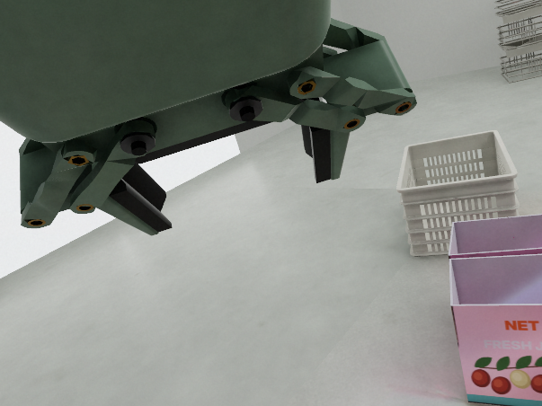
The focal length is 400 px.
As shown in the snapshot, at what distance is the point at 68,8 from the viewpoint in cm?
7.4

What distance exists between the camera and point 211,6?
0.08m

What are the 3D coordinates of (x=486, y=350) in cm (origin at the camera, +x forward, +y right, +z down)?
(86.0, 45.7, 31.3)

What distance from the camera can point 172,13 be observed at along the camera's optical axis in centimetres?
8.1

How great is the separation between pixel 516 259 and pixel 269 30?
104.9 cm

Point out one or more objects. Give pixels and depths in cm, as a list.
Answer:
- white crate (428, 220): 144.1 cm

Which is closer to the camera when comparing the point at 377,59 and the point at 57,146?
the point at 57,146

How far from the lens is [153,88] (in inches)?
3.90

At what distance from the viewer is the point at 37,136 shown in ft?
0.34

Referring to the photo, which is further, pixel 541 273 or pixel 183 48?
pixel 541 273

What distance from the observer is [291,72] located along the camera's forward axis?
4.68 inches

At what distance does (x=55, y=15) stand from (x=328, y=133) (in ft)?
0.35

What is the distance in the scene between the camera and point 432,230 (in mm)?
1444

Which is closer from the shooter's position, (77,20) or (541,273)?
(77,20)

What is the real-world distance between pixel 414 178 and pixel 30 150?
1906 millimetres

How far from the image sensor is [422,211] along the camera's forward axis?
1813 millimetres

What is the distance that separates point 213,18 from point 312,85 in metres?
0.04

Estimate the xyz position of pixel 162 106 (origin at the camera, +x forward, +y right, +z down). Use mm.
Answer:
(106, -29, -26)
